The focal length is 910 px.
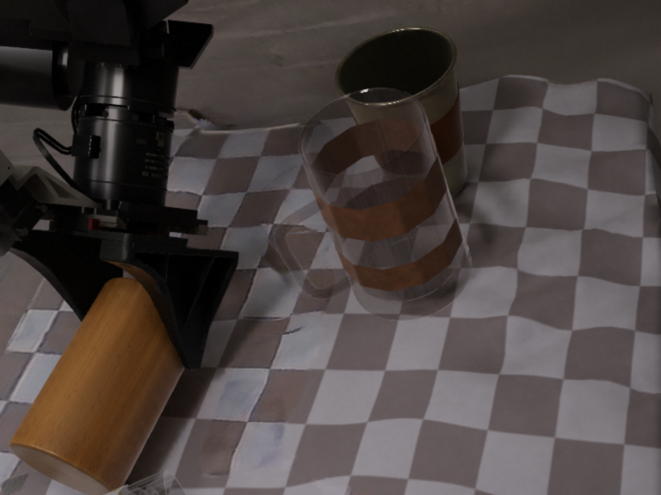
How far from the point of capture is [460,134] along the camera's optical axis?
0.629 meters

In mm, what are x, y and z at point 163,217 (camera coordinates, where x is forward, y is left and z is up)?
(544, 100, 18)

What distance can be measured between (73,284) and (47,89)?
0.127 metres

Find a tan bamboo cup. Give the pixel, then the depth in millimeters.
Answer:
(125,403), 536 millimeters

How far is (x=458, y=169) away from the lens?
0.644m

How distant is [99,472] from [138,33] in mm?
248

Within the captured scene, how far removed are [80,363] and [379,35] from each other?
297 mm

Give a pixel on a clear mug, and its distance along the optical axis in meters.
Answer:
(351, 156), 0.585 meters

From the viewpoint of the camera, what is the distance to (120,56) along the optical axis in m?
0.503

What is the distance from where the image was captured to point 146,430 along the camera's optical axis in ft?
1.812

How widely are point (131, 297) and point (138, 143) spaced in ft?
0.317

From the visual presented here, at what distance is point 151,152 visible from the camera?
0.543m

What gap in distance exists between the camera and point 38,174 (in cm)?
48.1

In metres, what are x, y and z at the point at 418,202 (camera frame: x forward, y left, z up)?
(0.527, -0.051, 0.026)

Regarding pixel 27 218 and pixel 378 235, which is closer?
pixel 27 218

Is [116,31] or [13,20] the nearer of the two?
[116,31]

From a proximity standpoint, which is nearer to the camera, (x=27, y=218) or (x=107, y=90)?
(x=27, y=218)

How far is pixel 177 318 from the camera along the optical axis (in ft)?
1.832

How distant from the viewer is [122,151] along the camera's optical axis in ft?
1.753
